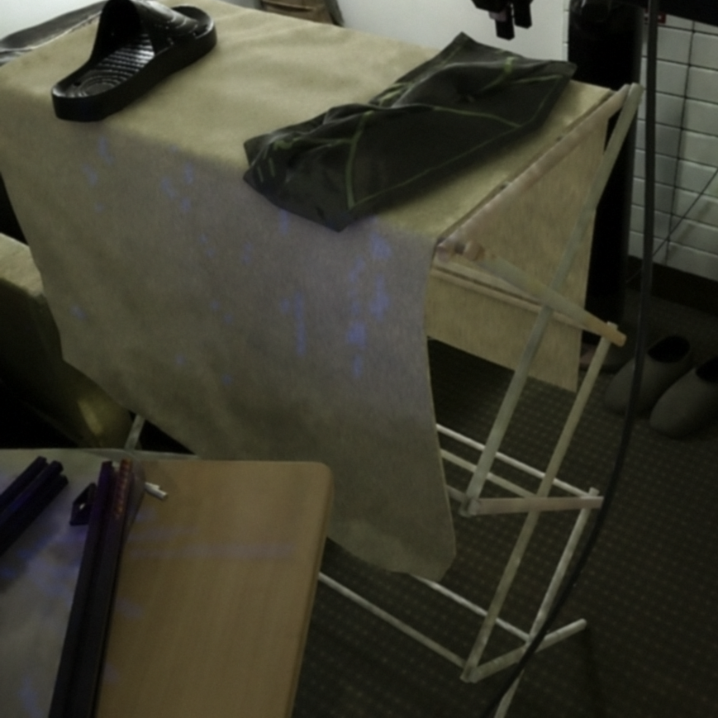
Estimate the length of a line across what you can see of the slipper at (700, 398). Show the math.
Physical span ≈ 10.9 cm
Edge pixels: (683, 376), (714, 416)
Span in pixels = √((714 - 683)² + (416 - 376)²) = 51 px
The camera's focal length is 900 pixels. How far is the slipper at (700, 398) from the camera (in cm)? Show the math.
Distance = focal length × physical span / span in pixels = 900 × 10.9 / 51 = 192.4 cm
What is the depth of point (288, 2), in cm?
244.1
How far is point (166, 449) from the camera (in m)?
2.033
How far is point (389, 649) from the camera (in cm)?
159.7
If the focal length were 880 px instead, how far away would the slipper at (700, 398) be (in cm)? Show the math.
Distance = focal length × physical span / span in pixels = 880 × 10.9 / 51 = 188.1 cm
